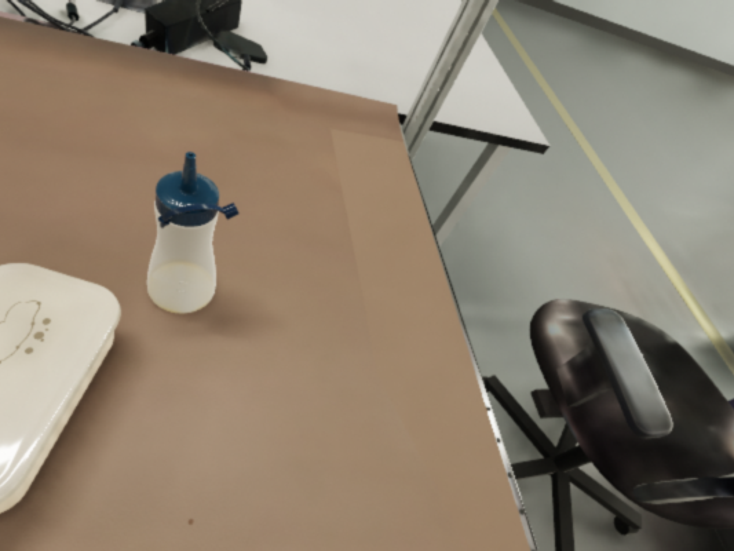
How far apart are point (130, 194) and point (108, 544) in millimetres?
396

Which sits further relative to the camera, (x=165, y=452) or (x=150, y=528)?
(x=165, y=452)

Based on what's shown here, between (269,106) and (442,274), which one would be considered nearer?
(442,274)

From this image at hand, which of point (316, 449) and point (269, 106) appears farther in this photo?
point (269, 106)

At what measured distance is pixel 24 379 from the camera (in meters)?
0.353

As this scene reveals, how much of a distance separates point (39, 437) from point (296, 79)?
0.763m

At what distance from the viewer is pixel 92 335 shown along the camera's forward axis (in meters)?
0.391

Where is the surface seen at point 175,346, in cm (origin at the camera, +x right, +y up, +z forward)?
(-20.4, -7.6, 47.8)

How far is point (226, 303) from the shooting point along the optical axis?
1.739ft

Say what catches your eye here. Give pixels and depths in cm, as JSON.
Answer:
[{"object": "translucent sauce bottle", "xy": [175, 280], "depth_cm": 46.2}]

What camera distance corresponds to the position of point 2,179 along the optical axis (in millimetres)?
523

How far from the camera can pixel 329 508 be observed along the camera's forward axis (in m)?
0.438

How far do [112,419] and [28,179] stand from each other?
324 mm

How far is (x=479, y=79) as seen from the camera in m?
1.191

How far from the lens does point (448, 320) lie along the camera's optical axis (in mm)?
638

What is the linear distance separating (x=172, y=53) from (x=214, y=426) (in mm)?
671

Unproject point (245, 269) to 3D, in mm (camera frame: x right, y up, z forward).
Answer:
(-153, 8, 568)

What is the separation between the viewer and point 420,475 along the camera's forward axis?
0.490m
